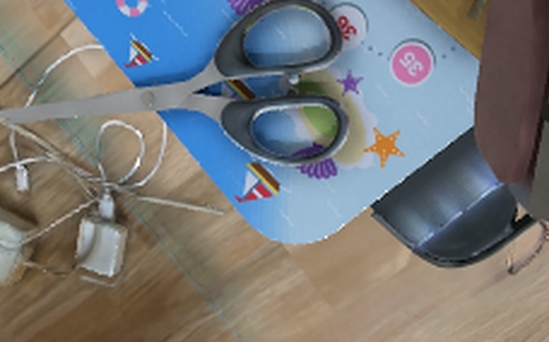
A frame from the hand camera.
depth at the black handled scissors seen at <155, 97> = 37.9 cm
depth at the white charging cable seen at <107, 203> = 70.0 cm
depth at point <321, 124> = 37.1 cm
depth at the white charger seen at <107, 249> = 69.7 cm
depth at point <405, 258> = 66.5 cm
depth at point <246, 61> = 36.6 cm
point <184, 331> behind point <540, 6> (depth) = 60.4 cm
point <222, 237> camera range = 69.7 cm
